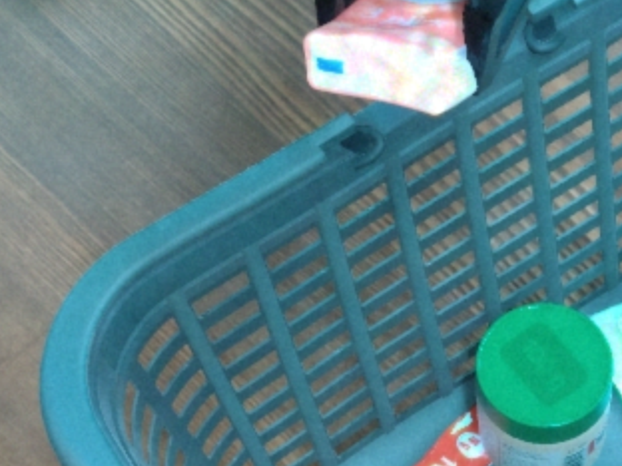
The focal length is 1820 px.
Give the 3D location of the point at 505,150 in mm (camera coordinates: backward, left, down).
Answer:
(-1069, -114, -49)

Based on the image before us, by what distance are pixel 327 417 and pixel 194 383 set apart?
143 millimetres

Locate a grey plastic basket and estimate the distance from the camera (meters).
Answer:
(200, 237), 0.748 meters

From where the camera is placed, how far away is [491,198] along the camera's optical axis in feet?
2.766

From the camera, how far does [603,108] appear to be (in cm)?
83.8

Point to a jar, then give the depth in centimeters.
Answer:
(545, 459), 89.4 centimeters

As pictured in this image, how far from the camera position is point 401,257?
837mm

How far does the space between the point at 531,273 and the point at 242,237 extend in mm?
310

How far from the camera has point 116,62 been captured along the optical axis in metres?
1.138

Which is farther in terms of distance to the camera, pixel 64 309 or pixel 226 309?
pixel 226 309

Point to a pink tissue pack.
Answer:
(381, 42)

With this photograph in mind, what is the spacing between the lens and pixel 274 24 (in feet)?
3.727

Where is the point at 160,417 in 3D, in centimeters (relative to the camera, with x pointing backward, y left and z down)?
(-78.9, 6.5, 8.0)

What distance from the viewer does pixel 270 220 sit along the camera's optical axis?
759mm

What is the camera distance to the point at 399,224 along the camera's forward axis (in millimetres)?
815

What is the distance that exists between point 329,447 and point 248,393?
0.094 metres

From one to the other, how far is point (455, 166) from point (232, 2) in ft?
1.239

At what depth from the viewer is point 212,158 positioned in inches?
43.04
